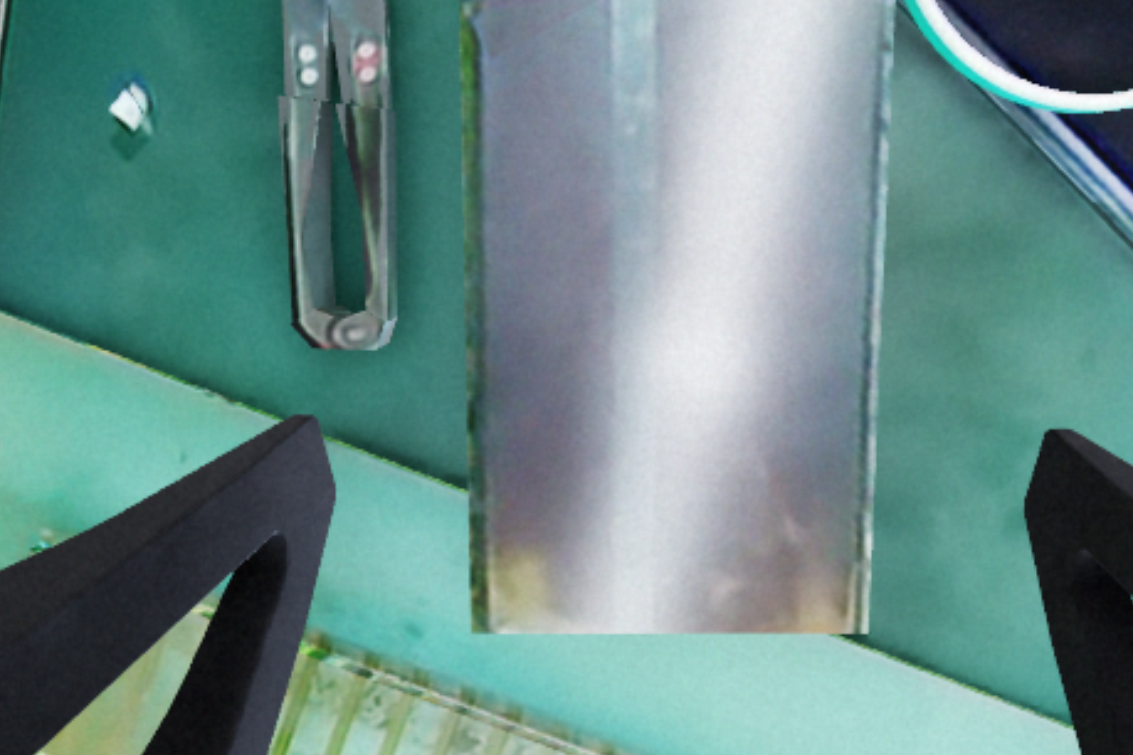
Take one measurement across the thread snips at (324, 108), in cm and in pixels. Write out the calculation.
Real size ≈ 2.5 cm
Endpoints: (279, 109), (391, 107)
Apparent size = √((391 - 279)² + (109 - 107)²) = 112 px
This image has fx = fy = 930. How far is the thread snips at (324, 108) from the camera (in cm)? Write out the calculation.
Distance = focal length × real size / apparent size = 930 × 2.5 / 112 = 20.8 cm
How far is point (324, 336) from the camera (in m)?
0.204
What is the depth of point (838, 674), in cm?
22.0
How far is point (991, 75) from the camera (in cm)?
18.5
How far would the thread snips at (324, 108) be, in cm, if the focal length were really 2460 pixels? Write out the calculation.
Distance = focal length × real size / apparent size = 2460 × 2.5 / 112 = 54.9 cm
